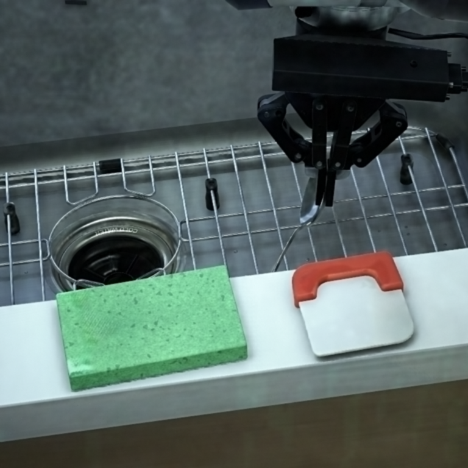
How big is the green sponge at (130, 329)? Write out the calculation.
Real size ≈ 11.7 cm
Edges: (62, 342), (237, 310)
Size in the image = sqrt((237 - 62)^2 + (342 - 310)^2) = 178 px
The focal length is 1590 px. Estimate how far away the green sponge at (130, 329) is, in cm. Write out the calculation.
Distance = focal length * real size / size in the image = 1590 * 11.7 / 178 = 104.5 cm
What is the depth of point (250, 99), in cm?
153.3
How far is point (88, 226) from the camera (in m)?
1.504
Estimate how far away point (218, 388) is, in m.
1.053
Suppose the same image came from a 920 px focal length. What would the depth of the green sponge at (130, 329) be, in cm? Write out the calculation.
Distance = focal length * real size / size in the image = 920 * 11.7 / 178 = 60.5 cm
